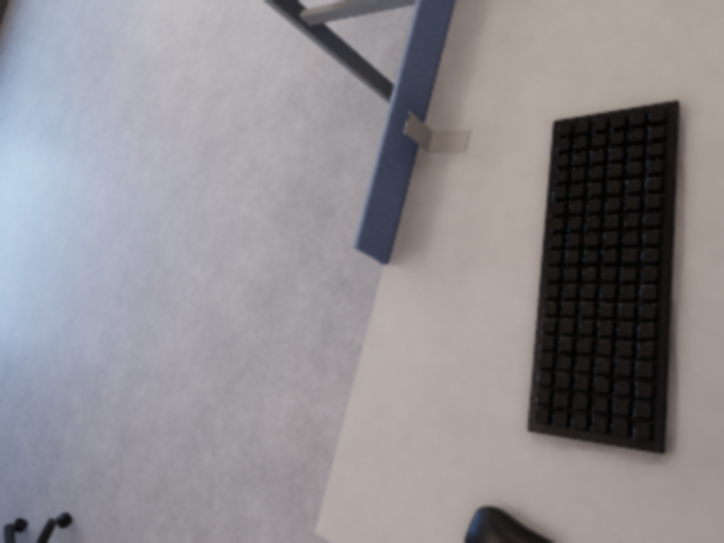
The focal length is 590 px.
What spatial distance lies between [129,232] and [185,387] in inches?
34.24

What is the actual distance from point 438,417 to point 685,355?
273 mm

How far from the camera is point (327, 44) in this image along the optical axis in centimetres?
154.3

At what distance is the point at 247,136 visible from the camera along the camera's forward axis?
2.268m

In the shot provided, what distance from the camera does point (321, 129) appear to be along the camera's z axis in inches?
80.08

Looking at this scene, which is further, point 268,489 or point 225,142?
point 225,142

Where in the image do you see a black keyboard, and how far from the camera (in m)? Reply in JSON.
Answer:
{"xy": [613, 349], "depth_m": 0.610}

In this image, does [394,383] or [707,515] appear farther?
[394,383]

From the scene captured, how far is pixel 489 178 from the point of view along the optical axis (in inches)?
29.87

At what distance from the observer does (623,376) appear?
1.960ft

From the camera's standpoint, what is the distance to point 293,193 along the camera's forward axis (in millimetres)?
2040

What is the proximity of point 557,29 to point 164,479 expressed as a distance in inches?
75.99

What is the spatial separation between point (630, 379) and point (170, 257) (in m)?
2.073

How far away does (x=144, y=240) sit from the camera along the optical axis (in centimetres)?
252.7

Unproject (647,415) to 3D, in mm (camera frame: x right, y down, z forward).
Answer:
(269, 136, 574)

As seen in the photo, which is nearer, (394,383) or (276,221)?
(394,383)

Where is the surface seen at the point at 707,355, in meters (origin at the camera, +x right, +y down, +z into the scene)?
(0.324, 0.079, 0.575)

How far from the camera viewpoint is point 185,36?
8.967ft
